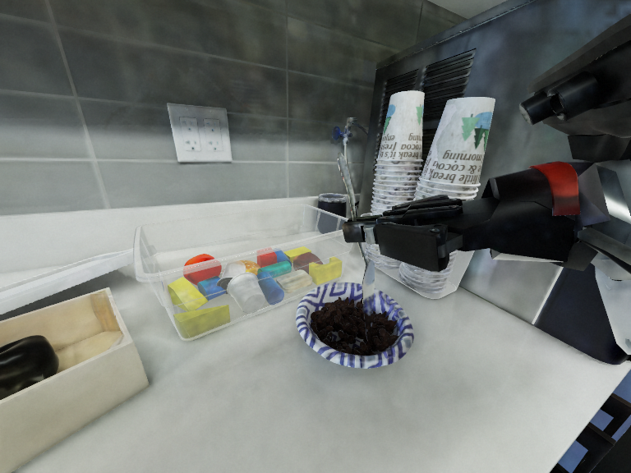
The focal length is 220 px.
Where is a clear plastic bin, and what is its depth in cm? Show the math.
Position in the image: (309, 241)
Opposite edges: (150, 284), (347, 257)
Apparent size = √((347 − 150)² + (284 − 257)²) = 199 px
Actual size ≈ 29.0 cm
Distance from the camera = focal length × actual size ÷ apparent size = 220 × 29.0 ÷ 199 = 32.1 cm
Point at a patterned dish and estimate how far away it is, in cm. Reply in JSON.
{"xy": [348, 288], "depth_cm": 35.6}
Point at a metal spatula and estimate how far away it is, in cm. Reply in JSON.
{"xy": [370, 280], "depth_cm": 25.9}
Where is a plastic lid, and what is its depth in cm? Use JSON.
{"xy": [23, 291], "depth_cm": 25.5}
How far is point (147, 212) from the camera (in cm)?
49.0
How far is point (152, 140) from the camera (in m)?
0.467
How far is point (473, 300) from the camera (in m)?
0.394
